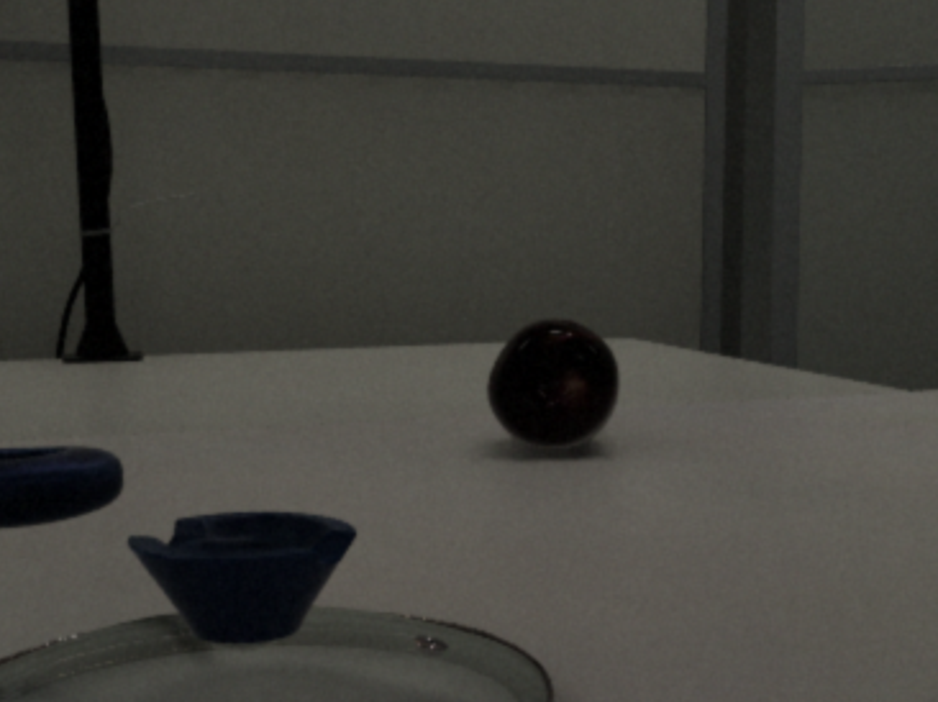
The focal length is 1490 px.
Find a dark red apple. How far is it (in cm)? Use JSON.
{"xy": [562, 395], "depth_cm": 86.2}
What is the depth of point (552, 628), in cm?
51.6
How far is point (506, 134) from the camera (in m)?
1.710
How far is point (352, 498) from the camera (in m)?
0.748
